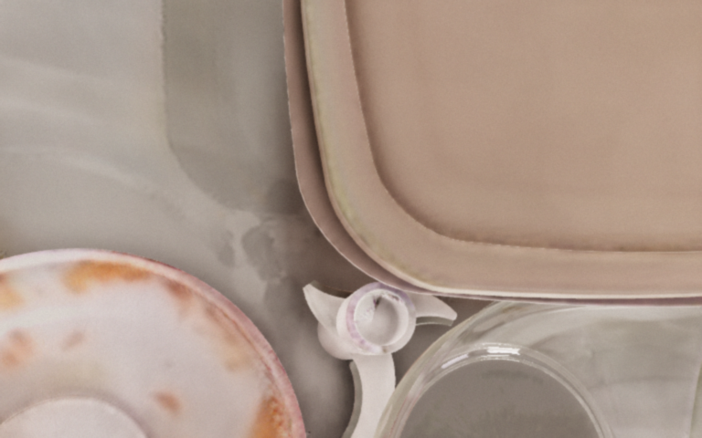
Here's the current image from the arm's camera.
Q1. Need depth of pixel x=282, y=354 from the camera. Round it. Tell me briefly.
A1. 0.19 metres, roughly.

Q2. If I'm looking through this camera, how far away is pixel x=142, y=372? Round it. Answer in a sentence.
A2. That's 0.15 metres.

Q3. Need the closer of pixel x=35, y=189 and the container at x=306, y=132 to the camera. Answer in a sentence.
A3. It looks like the container at x=306, y=132 is nearer.

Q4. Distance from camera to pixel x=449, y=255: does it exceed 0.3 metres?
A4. No

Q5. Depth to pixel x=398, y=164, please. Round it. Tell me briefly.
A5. 0.13 metres or so.

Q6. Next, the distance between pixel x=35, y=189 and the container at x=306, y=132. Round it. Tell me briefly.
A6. Straight line: 0.12 metres.

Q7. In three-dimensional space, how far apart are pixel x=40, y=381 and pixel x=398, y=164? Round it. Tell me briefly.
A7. ~0.11 metres

